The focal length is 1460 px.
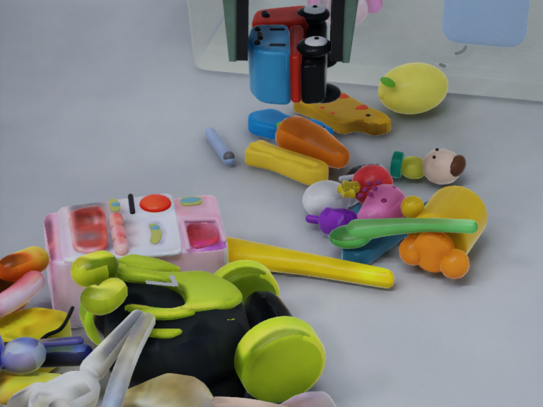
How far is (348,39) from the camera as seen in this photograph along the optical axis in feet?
3.071

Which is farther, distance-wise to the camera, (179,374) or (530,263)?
(530,263)

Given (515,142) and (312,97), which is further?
(515,142)

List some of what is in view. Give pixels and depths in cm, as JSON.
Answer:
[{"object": "small blue-grey tube", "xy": [219, 144], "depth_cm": 111.0}, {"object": "pale yellow round toy", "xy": [400, 96], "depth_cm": 115.2}, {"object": "long yellow stick", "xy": [311, 268], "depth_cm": 95.6}]

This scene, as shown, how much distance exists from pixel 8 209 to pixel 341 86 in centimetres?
32.4

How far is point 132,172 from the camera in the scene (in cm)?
108.9

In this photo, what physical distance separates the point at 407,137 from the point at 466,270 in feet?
0.721

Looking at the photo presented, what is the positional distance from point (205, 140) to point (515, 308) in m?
0.312

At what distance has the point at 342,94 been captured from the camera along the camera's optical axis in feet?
3.872

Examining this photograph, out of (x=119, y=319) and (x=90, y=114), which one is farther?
(x=90, y=114)

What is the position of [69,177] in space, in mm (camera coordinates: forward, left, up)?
(1081, 149, 19)

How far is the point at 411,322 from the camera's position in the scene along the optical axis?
3.014ft

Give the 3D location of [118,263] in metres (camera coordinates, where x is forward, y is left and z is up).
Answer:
(0.838, 0.088, -0.034)

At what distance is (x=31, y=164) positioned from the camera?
1098 mm

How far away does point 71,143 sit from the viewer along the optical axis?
3.707 ft

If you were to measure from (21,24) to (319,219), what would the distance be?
45.7cm

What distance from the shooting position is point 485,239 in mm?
1008

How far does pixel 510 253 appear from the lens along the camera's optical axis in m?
0.992
